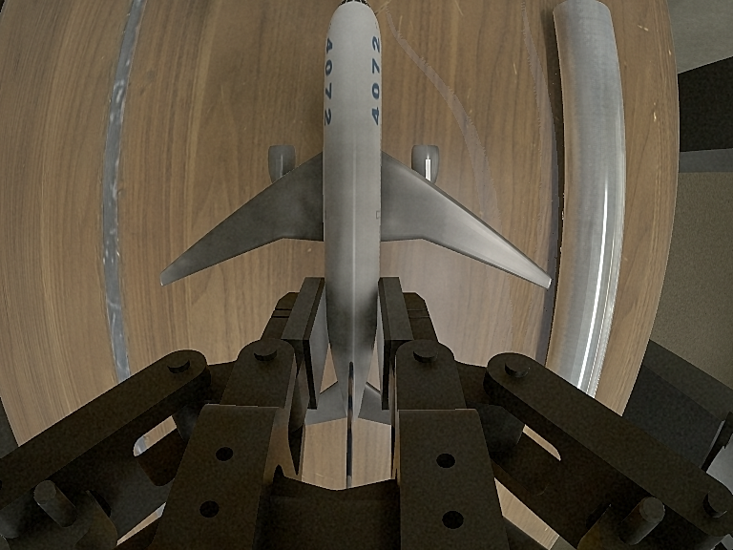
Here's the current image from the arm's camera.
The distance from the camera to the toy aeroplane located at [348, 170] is 9.2 centimeters.
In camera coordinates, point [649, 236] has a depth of 23.1 centimeters.
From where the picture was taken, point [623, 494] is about 3.9 centimeters away.
